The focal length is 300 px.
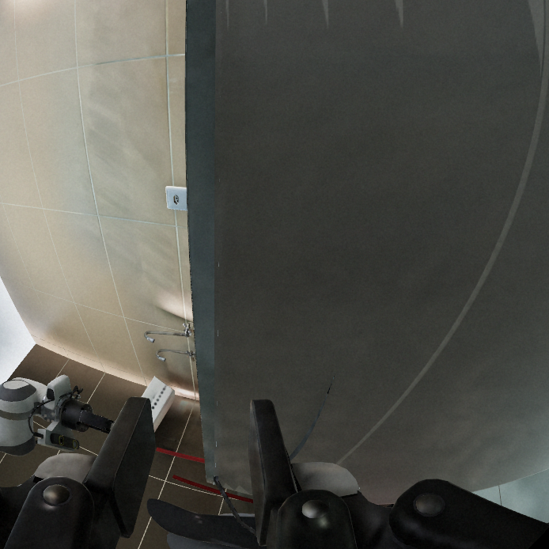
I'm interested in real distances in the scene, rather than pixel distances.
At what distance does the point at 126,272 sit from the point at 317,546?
50.99 inches

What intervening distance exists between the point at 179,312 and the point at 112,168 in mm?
671

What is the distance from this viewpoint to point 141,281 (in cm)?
118.5

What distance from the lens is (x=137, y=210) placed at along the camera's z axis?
97.6 centimetres

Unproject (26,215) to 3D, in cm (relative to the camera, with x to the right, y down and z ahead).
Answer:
(-113.8, -24.0, 104.3)

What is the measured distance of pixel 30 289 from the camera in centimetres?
137.4

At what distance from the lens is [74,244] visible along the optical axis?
1.108m

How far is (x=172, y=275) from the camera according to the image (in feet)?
3.753

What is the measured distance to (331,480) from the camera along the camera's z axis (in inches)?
2.08

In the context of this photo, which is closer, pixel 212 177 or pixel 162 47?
pixel 212 177

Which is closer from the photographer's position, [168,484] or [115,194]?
[115,194]

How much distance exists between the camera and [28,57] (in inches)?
23.78

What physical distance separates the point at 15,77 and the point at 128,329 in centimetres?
129.7

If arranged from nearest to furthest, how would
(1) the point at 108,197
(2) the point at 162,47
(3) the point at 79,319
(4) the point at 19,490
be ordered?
1. (4) the point at 19,490
2. (2) the point at 162,47
3. (1) the point at 108,197
4. (3) the point at 79,319

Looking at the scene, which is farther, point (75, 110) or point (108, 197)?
point (108, 197)

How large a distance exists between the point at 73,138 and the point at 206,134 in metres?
1.086

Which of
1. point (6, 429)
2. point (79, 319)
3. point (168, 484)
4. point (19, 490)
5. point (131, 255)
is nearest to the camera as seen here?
point (19, 490)

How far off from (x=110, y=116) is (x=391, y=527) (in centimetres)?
105.1

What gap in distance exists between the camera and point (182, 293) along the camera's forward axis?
1199mm

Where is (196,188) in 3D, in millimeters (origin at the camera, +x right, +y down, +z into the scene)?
(-23, -25, 85)

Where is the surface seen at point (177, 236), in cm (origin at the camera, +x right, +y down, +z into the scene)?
(-34.2, -13.3, 102.5)

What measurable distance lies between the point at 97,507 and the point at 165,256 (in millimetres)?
1123

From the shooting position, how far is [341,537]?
1.32 inches
